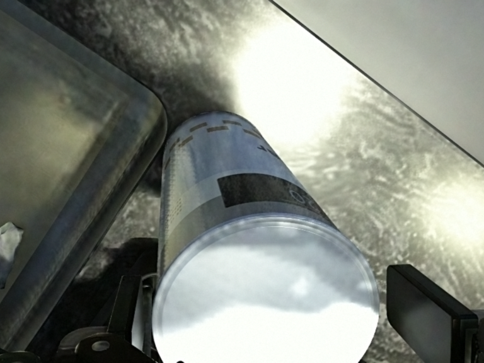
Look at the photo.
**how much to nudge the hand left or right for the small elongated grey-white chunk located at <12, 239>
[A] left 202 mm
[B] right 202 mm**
A

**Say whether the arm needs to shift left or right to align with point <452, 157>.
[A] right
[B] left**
A

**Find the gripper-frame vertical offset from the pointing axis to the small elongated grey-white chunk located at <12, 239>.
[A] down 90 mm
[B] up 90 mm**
A

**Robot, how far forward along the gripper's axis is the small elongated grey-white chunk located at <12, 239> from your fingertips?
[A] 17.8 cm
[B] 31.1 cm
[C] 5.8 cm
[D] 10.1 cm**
B

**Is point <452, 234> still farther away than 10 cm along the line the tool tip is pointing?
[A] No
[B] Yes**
B

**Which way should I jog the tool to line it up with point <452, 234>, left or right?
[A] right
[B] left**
A

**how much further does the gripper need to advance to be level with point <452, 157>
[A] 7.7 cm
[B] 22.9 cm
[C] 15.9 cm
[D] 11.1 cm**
C

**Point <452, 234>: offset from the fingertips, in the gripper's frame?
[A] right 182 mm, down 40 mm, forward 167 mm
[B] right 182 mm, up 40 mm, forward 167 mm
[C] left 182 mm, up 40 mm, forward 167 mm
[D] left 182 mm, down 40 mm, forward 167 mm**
A

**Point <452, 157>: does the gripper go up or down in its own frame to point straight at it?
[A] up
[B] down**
A

